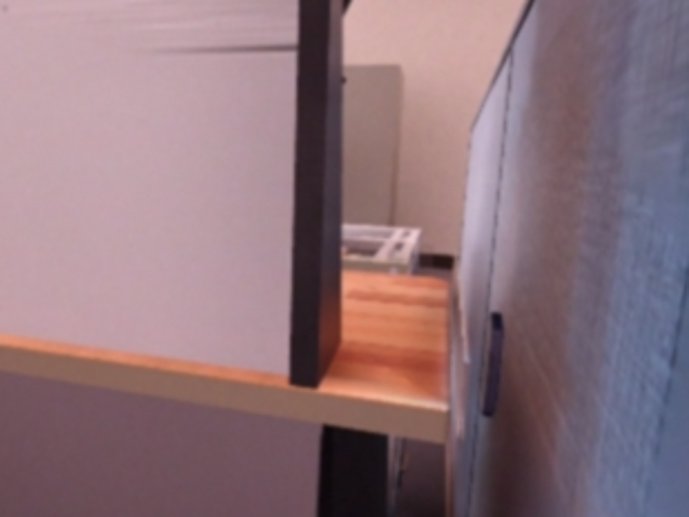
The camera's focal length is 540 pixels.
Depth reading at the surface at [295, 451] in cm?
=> I'd estimate 20.1 centimetres.
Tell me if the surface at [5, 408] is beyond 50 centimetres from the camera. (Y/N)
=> N
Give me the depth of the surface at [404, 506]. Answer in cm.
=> Maybe 102.2 centimetres.
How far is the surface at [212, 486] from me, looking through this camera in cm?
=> Somewhere near 20.9 centimetres.
